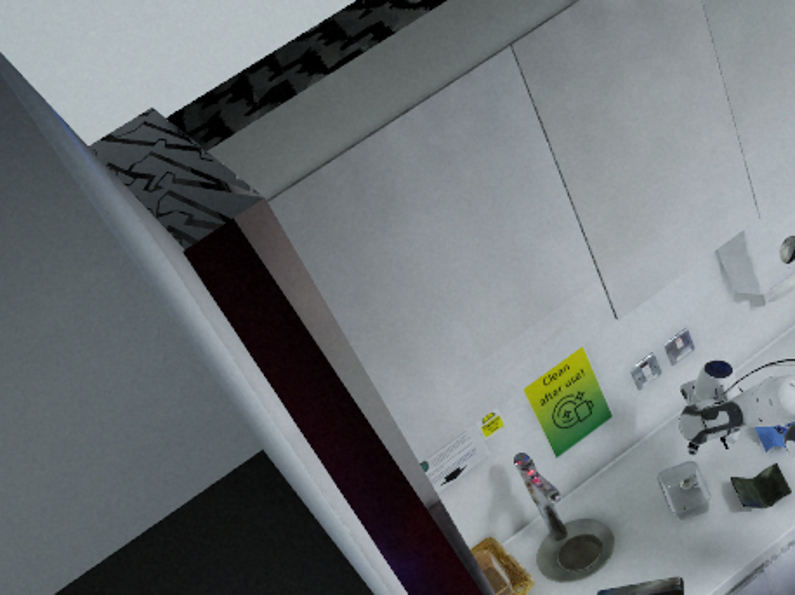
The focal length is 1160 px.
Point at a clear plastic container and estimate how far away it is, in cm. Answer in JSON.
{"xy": [672, 490], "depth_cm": 317.0}
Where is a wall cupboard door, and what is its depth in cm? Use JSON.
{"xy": [608, 77], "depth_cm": 244.0}
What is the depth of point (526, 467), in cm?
302.0
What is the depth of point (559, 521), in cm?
315.6
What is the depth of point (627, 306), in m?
2.73
